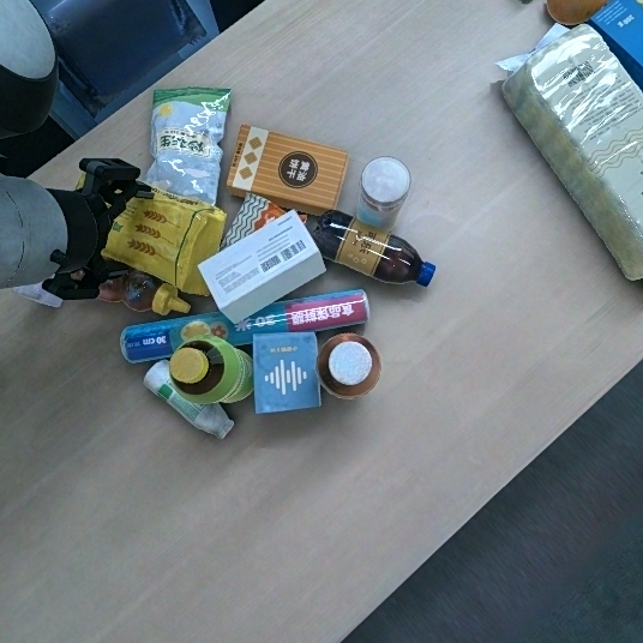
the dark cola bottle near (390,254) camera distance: 58 centimeters
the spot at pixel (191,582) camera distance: 59 centimeters
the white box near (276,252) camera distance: 54 centimeters
